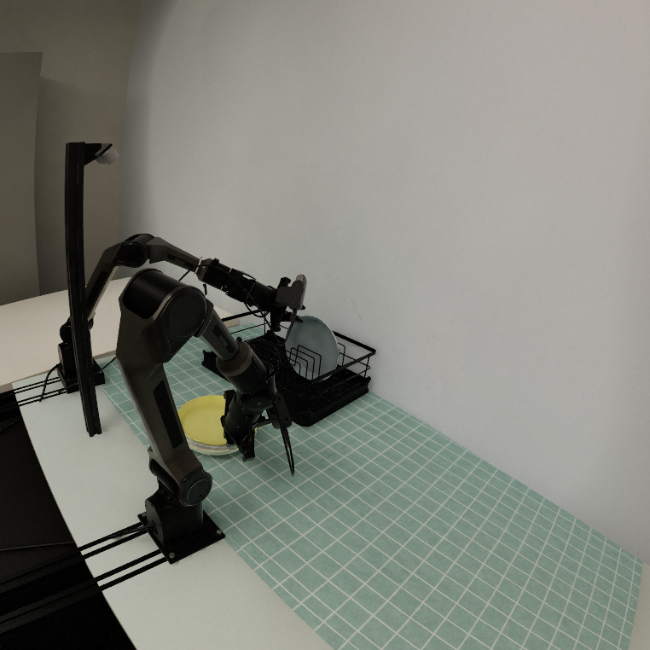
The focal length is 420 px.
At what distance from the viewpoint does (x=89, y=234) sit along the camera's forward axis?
224.6 cm

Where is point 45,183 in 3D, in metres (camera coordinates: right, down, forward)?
(-1.552, -0.882, 1.932)

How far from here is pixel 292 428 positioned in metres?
0.968

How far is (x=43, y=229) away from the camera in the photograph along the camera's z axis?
6.605 ft

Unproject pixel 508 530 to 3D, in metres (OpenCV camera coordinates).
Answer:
(0.396, 0.413, 0.741)

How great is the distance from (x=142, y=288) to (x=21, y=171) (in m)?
1.704

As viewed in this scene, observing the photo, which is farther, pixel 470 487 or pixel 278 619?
pixel 470 487

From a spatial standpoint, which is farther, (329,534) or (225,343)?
(329,534)

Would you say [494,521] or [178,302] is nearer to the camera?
[178,302]

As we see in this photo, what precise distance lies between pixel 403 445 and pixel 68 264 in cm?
84.1

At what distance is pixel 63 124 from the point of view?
6.161 feet

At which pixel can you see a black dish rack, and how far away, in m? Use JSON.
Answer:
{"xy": [289, 371], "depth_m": 0.970}

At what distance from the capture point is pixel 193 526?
59.6cm

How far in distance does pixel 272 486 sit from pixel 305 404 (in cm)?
30.8

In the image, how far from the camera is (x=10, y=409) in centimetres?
82.7

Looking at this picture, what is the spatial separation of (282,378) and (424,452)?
445 mm

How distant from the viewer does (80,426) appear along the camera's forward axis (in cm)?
82.6

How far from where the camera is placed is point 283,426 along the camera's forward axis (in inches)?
30.05
